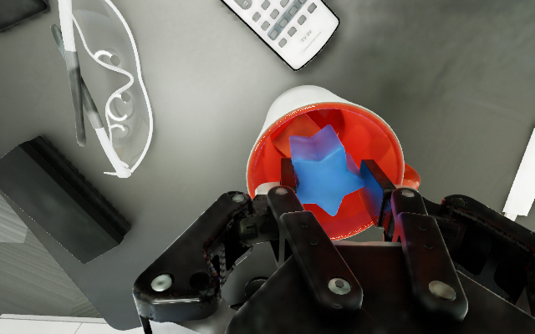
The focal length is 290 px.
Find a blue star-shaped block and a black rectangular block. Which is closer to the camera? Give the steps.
Blue star-shaped block: at (315, 156), depth ≈ 16.1 cm
Black rectangular block: at (34, 189), depth ≈ 27.0 cm
Compare the depths: 16.1 < 27.0
Answer: blue star-shaped block
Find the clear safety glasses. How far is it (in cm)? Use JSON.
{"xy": [106, 22], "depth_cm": 23.1}
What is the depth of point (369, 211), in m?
0.15
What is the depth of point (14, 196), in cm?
27.4
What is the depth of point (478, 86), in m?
0.25
